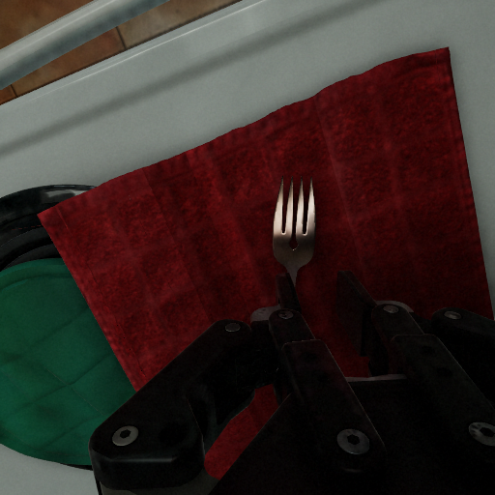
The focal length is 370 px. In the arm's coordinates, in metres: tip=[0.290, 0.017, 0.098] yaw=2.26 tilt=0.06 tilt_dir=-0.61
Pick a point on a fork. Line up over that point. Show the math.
Fork: at (305, 253)
Going straight down, the gripper lands at: (299, 251)
Offset right in the image ≈ 0.003 m
Offset up in the image ≈ -0.003 m
Image right, in the arm's axes = (cos(yaw), sin(yaw)) = (cos(2.26), sin(2.26)) = (-0.636, 0.772)
Image up, in the arm's axes = (-sin(yaw), cos(yaw)) = (-0.772, -0.636)
Move = offset right × image right + offset up × image up = 0.003 × (-0.636, 0.772) + (-0.003) × (-0.772, -0.636) = (0.000, 0.004) m
Target = tip + move = (0.290, 0.017) + (0.000, 0.004) = (0.290, 0.021) m
Distance to move = √(0.000² + 0.004²) = 0.004 m
Lined up before moving (within 0.02 m)? 0.004 < 0.02, so yes
